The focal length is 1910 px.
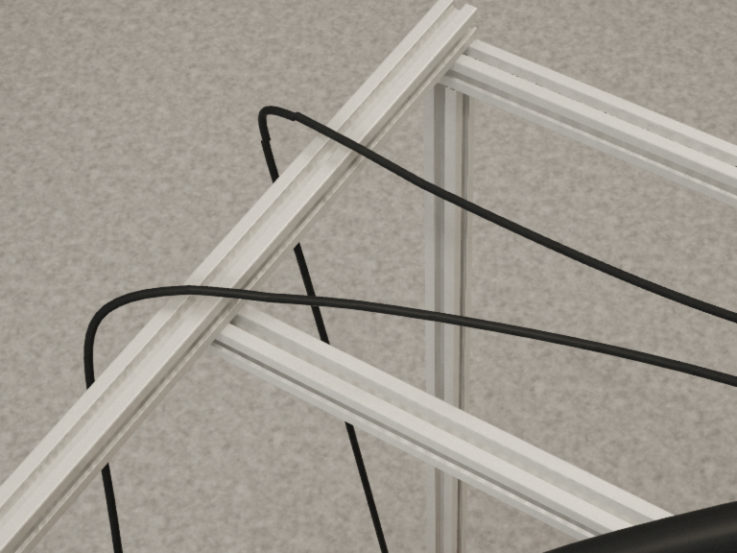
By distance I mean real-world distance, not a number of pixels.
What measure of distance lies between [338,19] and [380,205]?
0.258 meters

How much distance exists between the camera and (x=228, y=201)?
177.1 centimetres

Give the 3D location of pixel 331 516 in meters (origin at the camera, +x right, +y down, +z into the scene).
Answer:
(-0.030, 0.194, 1.545)

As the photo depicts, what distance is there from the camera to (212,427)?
1.605 meters

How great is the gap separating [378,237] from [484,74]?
31.69 inches

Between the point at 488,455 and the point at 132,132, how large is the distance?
1.100 m

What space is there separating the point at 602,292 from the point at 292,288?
0.904 ft

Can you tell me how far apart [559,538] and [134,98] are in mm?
637

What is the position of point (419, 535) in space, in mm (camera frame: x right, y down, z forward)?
(41, 208, 1531)

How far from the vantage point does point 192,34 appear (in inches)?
75.57

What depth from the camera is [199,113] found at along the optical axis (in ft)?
6.057

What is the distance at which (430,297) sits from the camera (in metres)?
1.094

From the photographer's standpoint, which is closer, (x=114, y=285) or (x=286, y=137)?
(x=114, y=285)

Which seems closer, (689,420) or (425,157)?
(425,157)

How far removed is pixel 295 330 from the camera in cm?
83.5

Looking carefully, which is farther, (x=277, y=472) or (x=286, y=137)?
(x=286, y=137)

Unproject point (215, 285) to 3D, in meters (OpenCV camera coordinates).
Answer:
(-0.067, 0.004, 0.835)

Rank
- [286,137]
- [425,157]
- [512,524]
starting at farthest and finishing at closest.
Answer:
[286,137]
[512,524]
[425,157]

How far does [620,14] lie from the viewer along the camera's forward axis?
75.57 inches

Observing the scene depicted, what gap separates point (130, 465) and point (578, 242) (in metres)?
0.453

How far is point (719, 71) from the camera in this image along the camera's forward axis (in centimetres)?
186.3

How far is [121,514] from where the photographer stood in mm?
1552

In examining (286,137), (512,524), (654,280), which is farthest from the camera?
(286,137)
